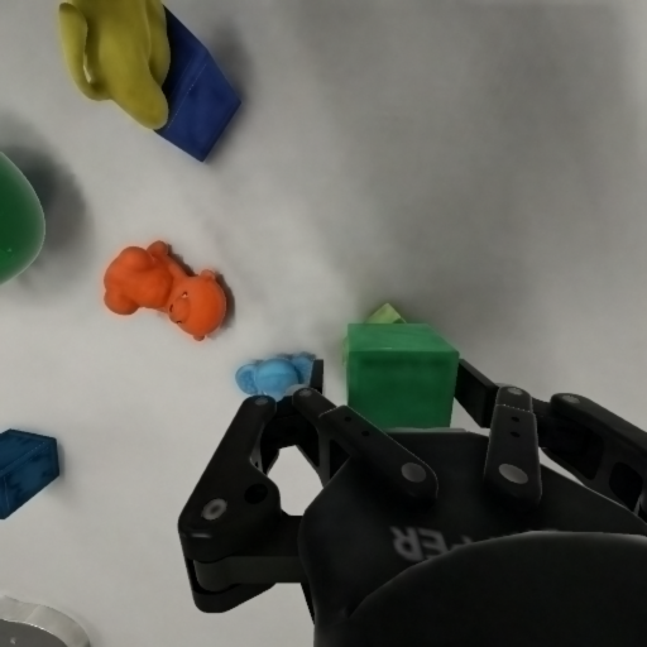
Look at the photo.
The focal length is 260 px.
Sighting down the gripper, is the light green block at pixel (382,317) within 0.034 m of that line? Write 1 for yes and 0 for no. 1
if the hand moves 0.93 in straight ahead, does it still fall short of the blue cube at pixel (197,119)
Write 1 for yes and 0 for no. 1
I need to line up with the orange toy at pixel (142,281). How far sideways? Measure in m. 0.176 left
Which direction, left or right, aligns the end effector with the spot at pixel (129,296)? left
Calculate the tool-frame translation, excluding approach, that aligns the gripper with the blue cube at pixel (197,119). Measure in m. 0.124 left and 0.157 up
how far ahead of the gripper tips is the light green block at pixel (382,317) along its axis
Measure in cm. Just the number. 4.7
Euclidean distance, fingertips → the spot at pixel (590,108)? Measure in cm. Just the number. 23.8
